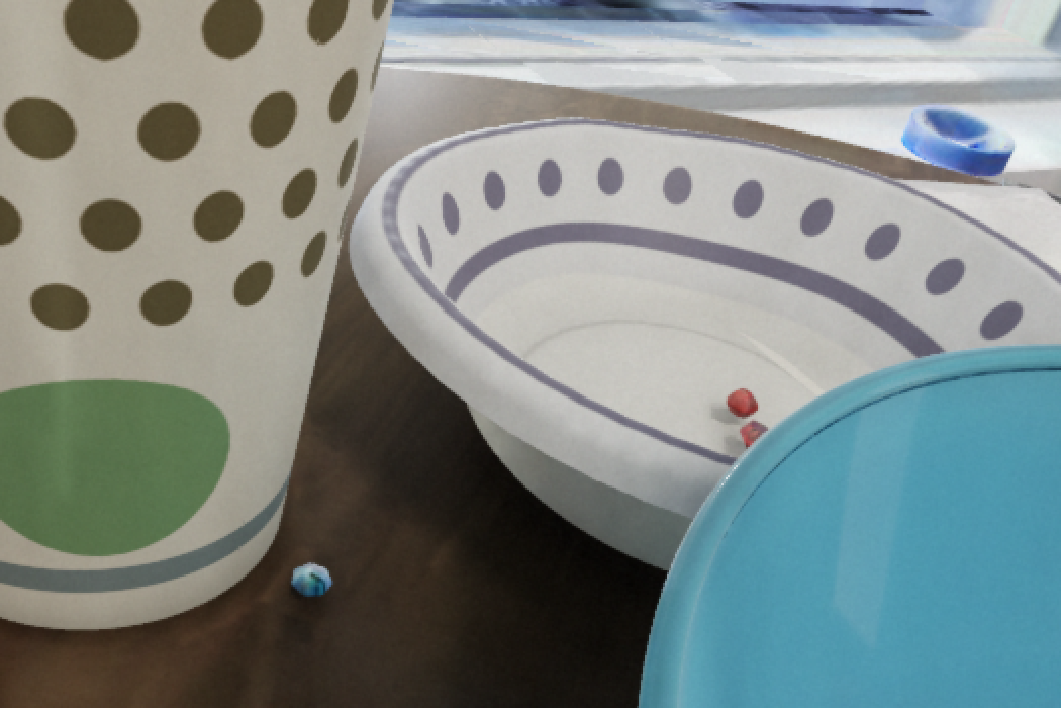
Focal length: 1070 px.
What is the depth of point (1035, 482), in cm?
14.2
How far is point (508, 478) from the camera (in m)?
0.21
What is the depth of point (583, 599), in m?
0.18
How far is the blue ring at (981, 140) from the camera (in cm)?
92.3
